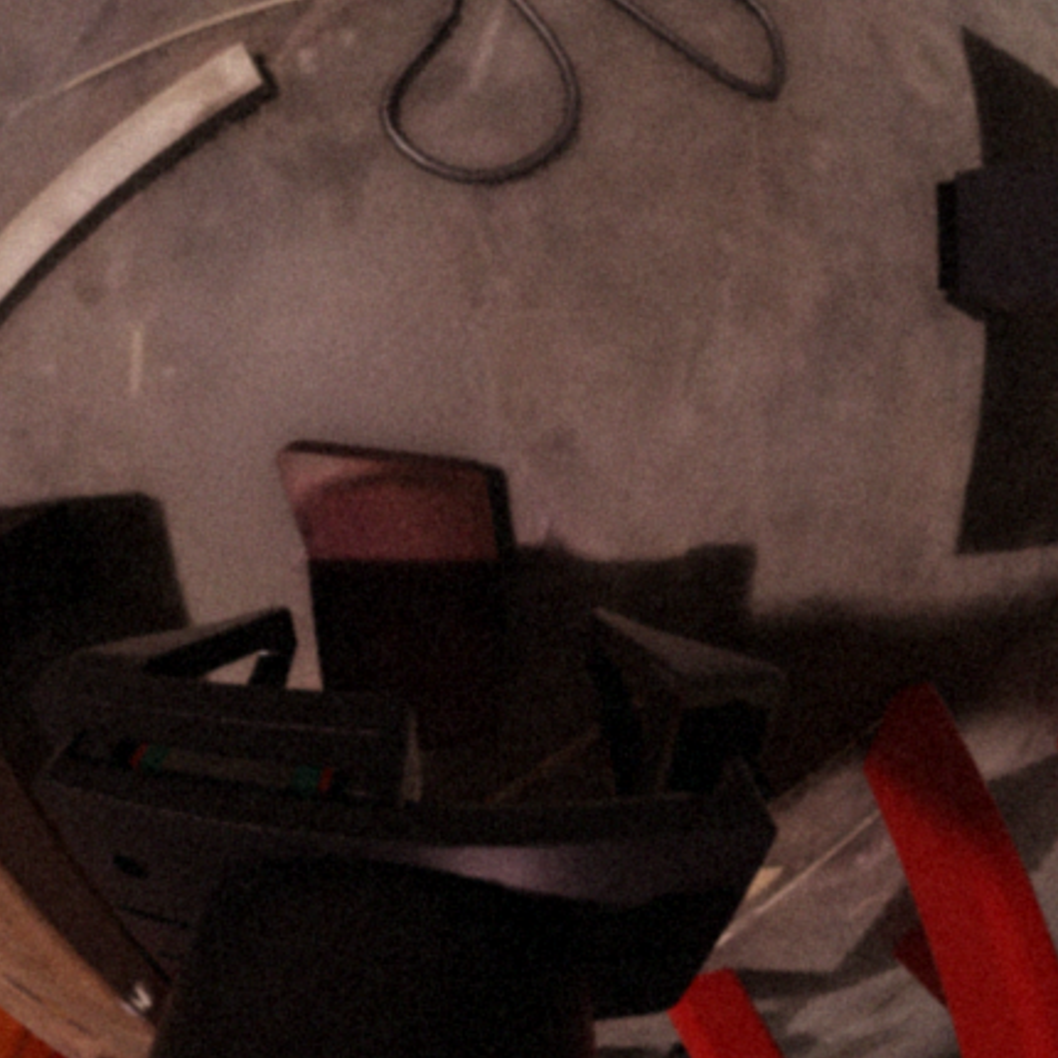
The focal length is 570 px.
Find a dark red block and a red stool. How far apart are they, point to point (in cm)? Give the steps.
Dark red block: at (414, 525), depth ≈ 15.5 cm
Red stool: at (928, 783), depth ≈ 16.5 cm
Difference in the image plane ≈ 22.6 cm
Depth difference = 16.5 - 15.5 = 1.0 cm
Straight-line distance = sqrt(difference in the image plane^2 + depth difference^2) = sqrt(22.6^2 + 1.0^2) = 22.6 cm
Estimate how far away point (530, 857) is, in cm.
5.6
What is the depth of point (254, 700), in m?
0.076
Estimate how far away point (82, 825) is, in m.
0.058
